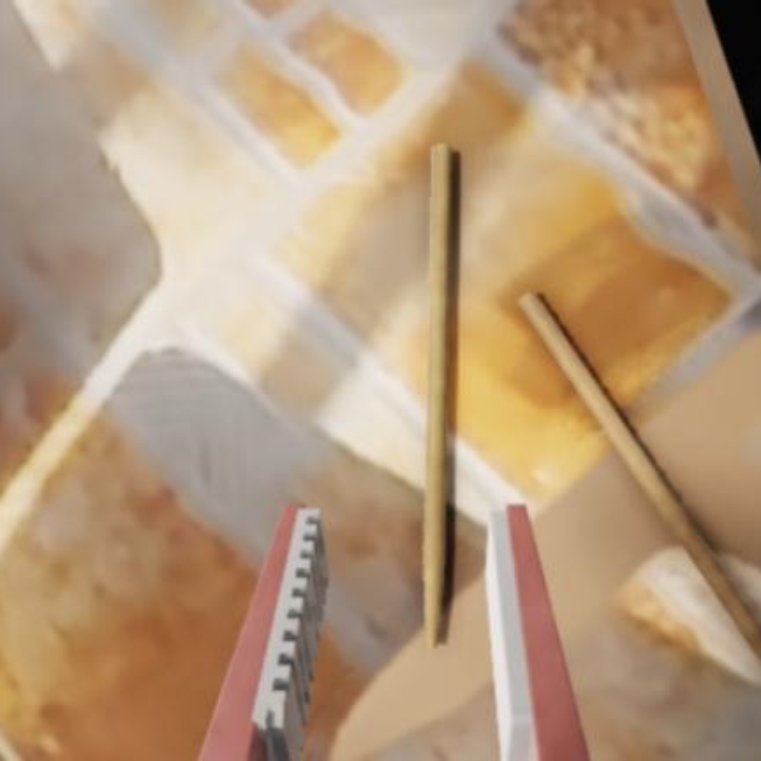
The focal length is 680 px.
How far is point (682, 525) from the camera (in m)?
0.221
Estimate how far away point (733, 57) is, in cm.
9.6
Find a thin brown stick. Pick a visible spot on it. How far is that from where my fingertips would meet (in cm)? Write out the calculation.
Where the fingertips would meet: at (405, 543), depth ≈ 13.2 cm
Thin brown stick: at (432, 425), depth ≈ 22.4 cm
Ahead = object depth - fingertip depth = 22.4 - 13.2 = 9.2 cm
Right of the fingertips ≈ 0.6 cm
Down from the fingertips ≈ -1.7 cm
Total distance = sqrt(ahead^2 + right^2 + down^2) = sqrt(9.2^2 + 0.6^2 + (-1.7)^2) = 9.4 cm
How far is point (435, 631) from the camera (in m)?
0.220
